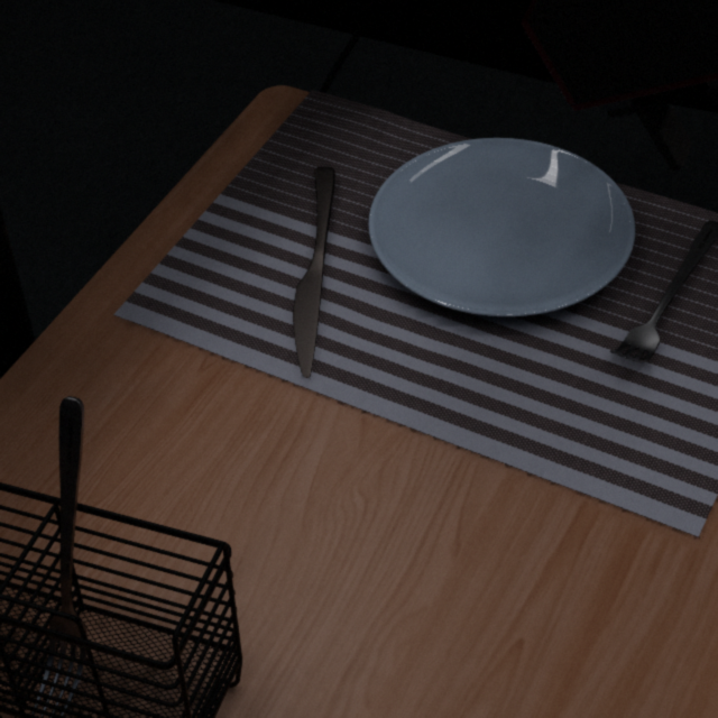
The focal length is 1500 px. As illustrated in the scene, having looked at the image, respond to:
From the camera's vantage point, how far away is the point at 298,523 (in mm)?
974

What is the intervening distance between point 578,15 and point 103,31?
1594 mm

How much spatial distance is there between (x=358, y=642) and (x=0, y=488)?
23.5 cm

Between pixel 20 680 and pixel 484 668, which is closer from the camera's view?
pixel 20 680

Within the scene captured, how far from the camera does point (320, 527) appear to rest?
0.971 meters

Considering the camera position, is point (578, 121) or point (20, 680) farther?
point (578, 121)

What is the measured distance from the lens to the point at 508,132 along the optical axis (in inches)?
89.22

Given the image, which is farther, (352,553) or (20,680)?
(352,553)

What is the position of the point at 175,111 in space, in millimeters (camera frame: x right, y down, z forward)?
(-284, -383, 2323)

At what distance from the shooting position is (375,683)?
0.891 meters

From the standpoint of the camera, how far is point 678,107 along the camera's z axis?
2.299m

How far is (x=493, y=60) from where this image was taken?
2367mm

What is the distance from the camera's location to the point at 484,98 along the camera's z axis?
232.6cm

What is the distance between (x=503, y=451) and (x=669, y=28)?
30.2 centimetres

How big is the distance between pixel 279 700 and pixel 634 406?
1.066 feet

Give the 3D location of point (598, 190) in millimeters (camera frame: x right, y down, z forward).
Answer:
(186, -131, 1166)

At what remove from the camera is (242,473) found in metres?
1.003
